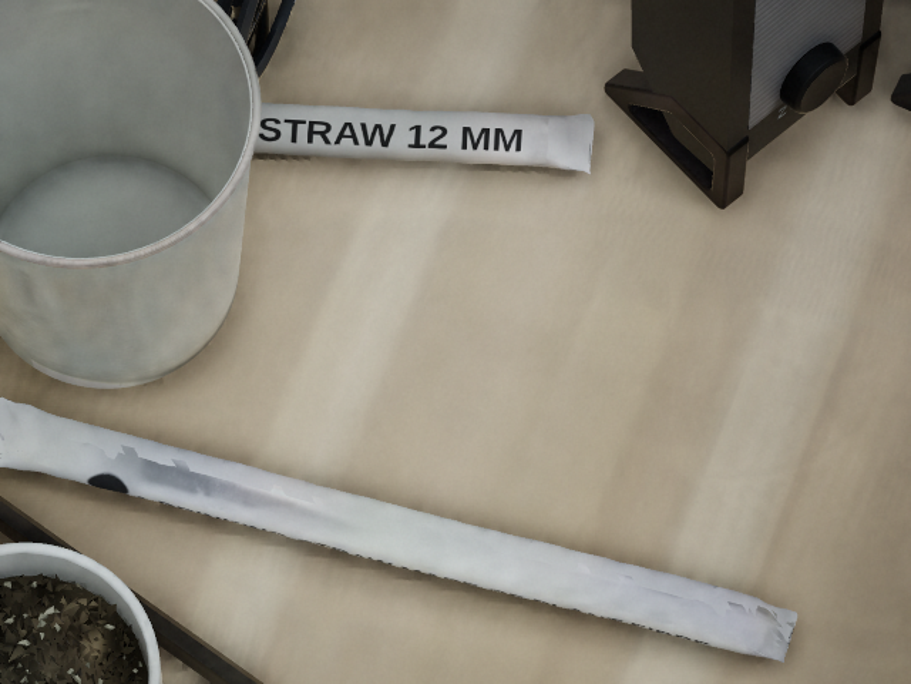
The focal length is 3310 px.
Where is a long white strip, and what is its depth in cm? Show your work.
Pixel: (305, 519)
Endpoints: (384, 562), (399, 505)
Apparent size = √((399 - 384)² + (562 - 505)²) = 59 px
True size ≈ 1.8 cm
Depth = focal length · true size / apparent size = 3310 · 1.8 / 59 = 101.0 cm
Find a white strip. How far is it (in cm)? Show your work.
Pixel: (343, 128)
Endpoints: (422, 161), (425, 111)
Apparent size = √((425 - 422)² + (161 - 111)²) = 50 px
True size ≈ 1.6 cm
Depth = focal length · true size / apparent size = 3310 · 1.6 / 50 = 105.9 cm
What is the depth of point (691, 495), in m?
1.03
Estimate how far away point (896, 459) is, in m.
1.03
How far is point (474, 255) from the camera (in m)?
1.06
